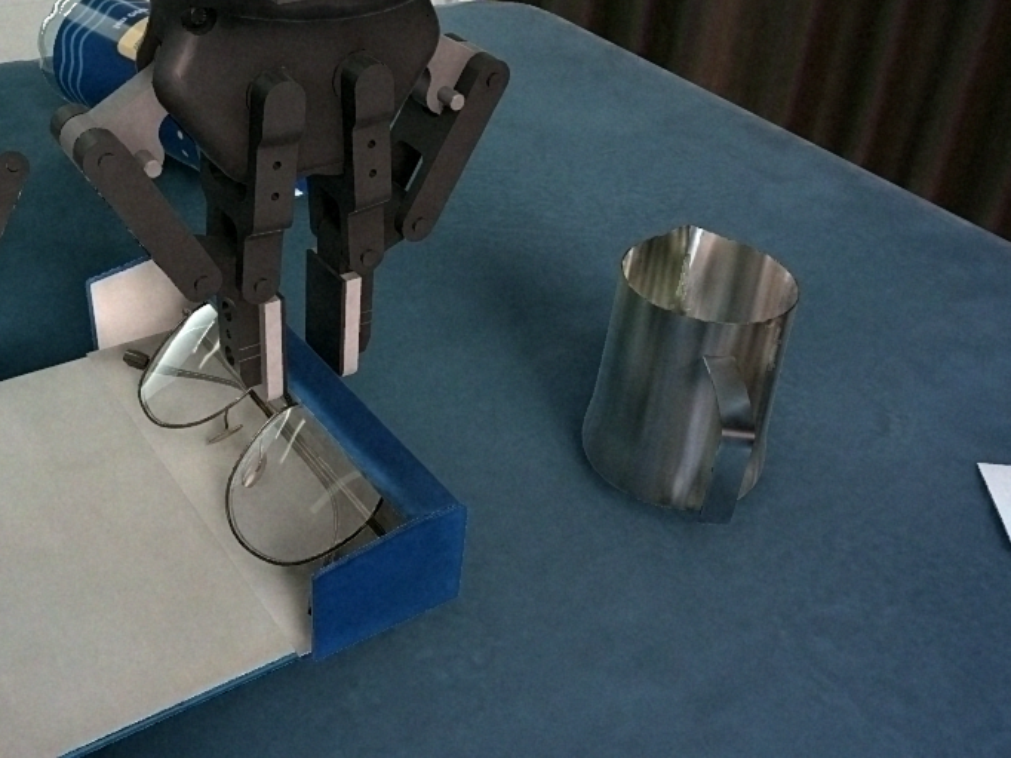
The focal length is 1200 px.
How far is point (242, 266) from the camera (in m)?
0.332
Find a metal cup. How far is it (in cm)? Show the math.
Position in the image: (728, 298)
Opposite edges: (658, 505), (722, 237)
Size in pixels = √((722 - 658)² + (505 - 237)²) = 276 px
True size ≈ 9.9 cm
Distance from the camera = focal length × true size / size in pixels = 1200 × 9.9 / 276 = 43.0 cm
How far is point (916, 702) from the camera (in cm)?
35.8
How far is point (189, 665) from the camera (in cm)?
31.7
